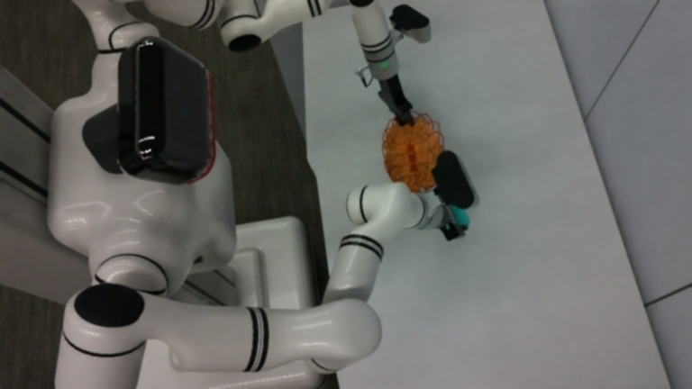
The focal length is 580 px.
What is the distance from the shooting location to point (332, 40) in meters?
1.400

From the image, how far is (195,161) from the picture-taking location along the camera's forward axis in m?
0.621

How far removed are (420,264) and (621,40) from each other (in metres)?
0.568

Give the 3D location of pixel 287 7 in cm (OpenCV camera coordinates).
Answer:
(-9.5, -30.5, 94.5)

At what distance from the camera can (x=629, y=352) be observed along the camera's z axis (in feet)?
3.573

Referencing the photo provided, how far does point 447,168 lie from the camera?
2.947ft

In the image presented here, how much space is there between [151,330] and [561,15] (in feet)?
3.813

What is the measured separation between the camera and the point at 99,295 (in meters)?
0.567

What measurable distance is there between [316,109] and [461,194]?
0.551 metres

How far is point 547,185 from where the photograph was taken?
122.1 cm

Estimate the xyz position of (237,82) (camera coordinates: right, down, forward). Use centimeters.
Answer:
(-42.3, -43.7, 225.8)

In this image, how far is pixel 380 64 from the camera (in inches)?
41.88

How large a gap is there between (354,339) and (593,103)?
86.8 centimetres

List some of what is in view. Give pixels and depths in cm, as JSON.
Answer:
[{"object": "orange basket", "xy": [401, 146], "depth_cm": 121.6}]

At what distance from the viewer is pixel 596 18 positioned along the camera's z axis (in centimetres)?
115.6

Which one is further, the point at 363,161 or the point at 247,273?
the point at 247,273

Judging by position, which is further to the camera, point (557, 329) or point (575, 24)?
point (575, 24)

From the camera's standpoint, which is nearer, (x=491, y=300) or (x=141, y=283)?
(x=141, y=283)
